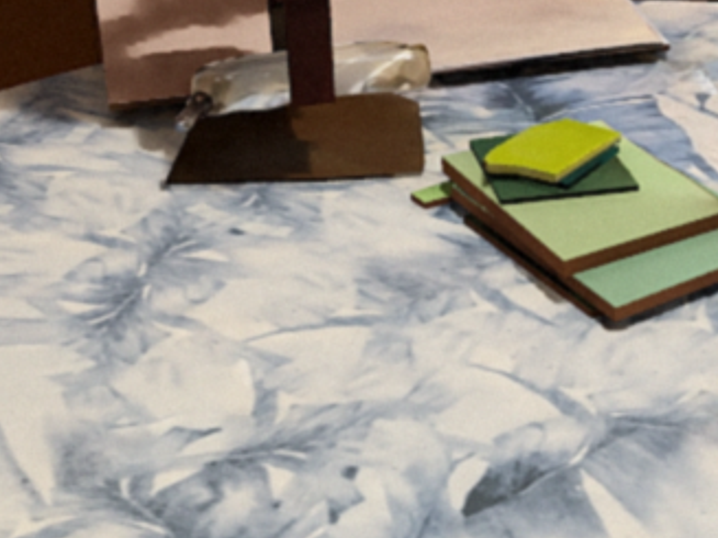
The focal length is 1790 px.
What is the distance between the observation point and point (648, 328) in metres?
0.794

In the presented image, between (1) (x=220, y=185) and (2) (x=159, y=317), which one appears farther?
(1) (x=220, y=185)

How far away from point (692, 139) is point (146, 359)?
0.350 m

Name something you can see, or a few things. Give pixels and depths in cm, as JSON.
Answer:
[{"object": "large mint tile", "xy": [694, 262], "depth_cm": 82.1}, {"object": "large pale green tile", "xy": [677, 196], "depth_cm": 86.3}]

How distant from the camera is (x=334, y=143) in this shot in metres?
0.984

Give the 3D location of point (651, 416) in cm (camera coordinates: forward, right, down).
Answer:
(73.0, 11.9, 6.1)

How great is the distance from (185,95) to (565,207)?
26.8 centimetres

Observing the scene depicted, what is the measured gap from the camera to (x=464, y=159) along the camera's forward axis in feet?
2.998

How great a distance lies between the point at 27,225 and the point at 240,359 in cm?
18.2

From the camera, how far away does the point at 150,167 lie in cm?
97.4

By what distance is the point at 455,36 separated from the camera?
3.596ft

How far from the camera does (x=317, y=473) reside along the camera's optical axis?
2.319 feet

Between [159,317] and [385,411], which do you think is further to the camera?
[159,317]

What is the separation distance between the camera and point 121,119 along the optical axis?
103.6 cm

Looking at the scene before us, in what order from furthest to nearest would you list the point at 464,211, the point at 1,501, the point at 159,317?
1. the point at 464,211
2. the point at 159,317
3. the point at 1,501

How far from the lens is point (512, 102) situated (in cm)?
103.7

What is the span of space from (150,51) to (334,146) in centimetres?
16.8

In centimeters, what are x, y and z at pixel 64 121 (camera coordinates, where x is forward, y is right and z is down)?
(103.6, -16.5, -8.3)
